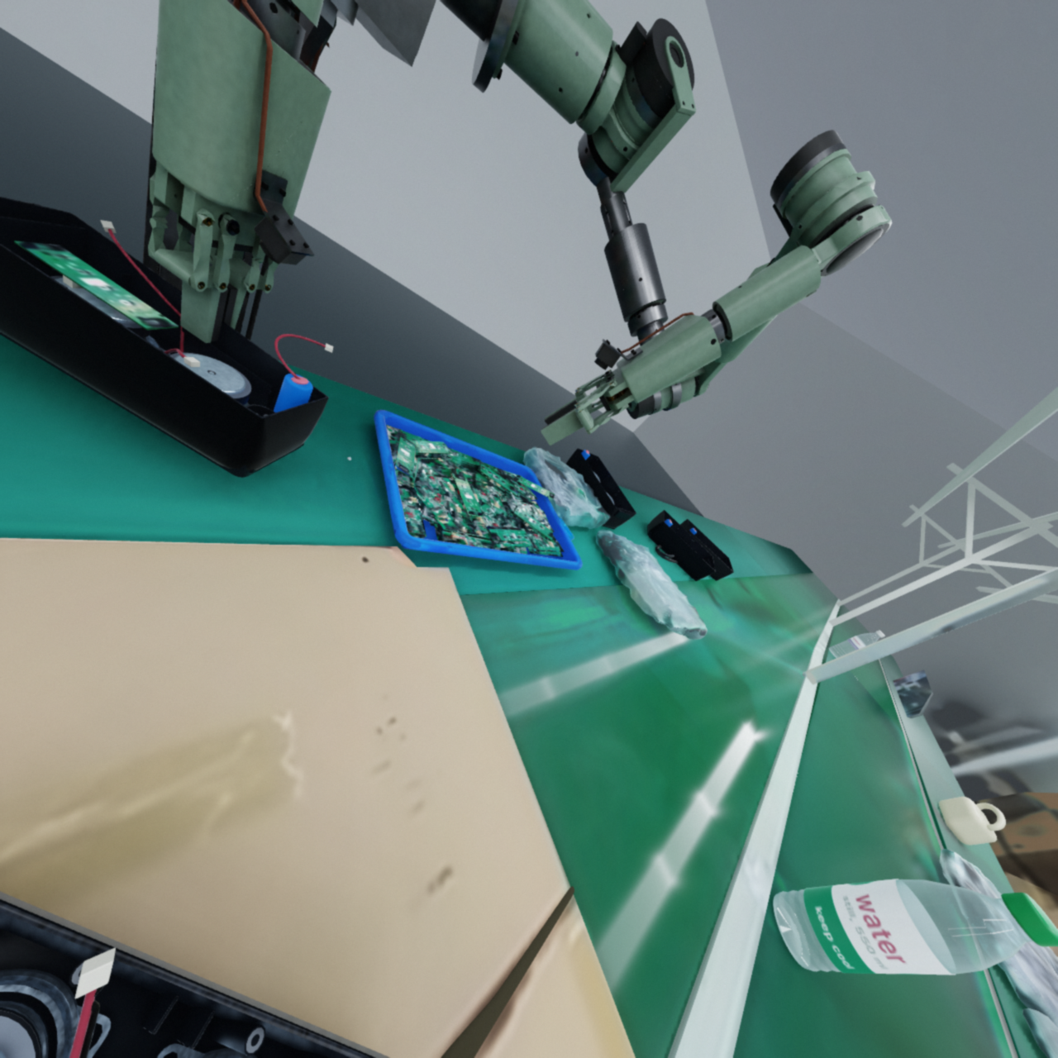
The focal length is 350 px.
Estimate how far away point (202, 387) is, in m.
0.249
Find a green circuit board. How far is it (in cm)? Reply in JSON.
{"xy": [122, 302], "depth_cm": 26.4}
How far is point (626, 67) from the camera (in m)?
0.465
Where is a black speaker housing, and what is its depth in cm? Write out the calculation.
Pixel: (595, 468)
Edges: (574, 452), (622, 523)
Size in the image = √((622 − 574)² + (523 − 452)²) = 86 px
True size ≈ 23.1 cm
Distance from the camera = focal length × true size ÷ size in the image = 350 × 23.1 ÷ 86 = 94.0 cm
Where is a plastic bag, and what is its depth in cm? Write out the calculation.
Pixel: (636, 575)
Edges: (605, 529), (692, 639)
Size in the image = √((692 − 605)² + (639 − 529)²) = 140 px
True size ≈ 27.7 cm
Distance from the camera = focal length × true size ÷ size in the image = 350 × 27.7 ÷ 140 = 69.2 cm
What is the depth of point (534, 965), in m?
0.238
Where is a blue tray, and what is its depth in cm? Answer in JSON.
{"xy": [438, 546], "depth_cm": 40.9}
